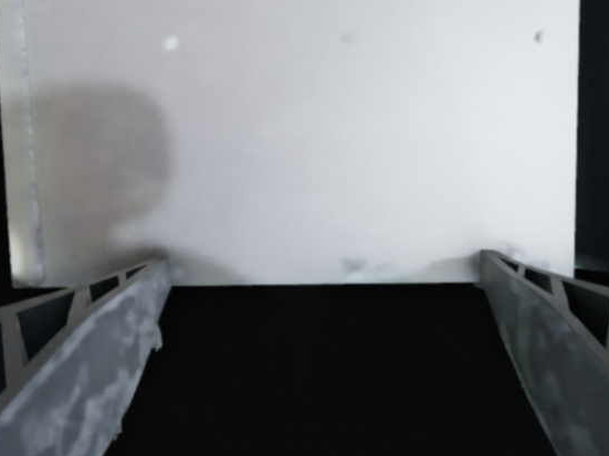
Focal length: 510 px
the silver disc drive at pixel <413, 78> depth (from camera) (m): 0.105
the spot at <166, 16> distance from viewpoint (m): 0.107
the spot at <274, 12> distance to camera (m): 0.105
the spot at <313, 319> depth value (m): 0.131
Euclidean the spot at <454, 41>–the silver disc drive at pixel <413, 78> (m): 0.012
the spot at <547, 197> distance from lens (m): 0.107
